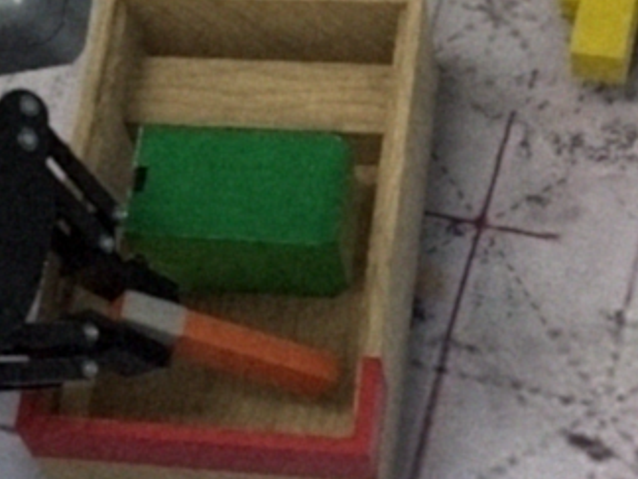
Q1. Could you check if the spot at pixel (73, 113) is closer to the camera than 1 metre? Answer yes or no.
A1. Yes.

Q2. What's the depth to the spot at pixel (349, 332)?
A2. 0.707 metres.

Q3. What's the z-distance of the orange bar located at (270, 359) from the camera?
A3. 0.666 metres.

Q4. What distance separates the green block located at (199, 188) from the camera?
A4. 0.694 metres.

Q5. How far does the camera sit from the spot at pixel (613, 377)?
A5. 0.697 metres.

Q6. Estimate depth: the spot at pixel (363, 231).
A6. 0.723 metres.

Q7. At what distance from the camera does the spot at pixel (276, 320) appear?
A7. 0.712 metres.

